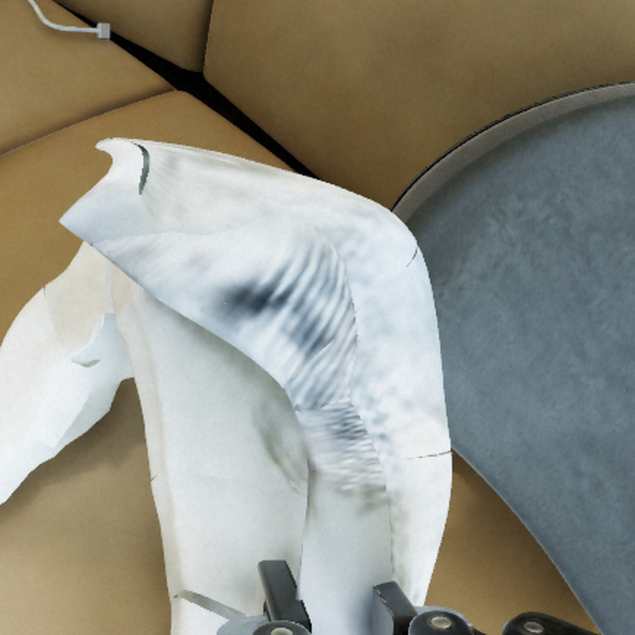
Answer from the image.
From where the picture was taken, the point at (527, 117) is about 10.5 inches away.
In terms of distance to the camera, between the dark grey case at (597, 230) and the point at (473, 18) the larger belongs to the point at (473, 18).
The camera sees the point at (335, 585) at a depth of 5.5 inches.
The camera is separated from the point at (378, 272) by 6.8 inches.
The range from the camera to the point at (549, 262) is 10.0 inches.
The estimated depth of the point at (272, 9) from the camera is 16.5 inches.
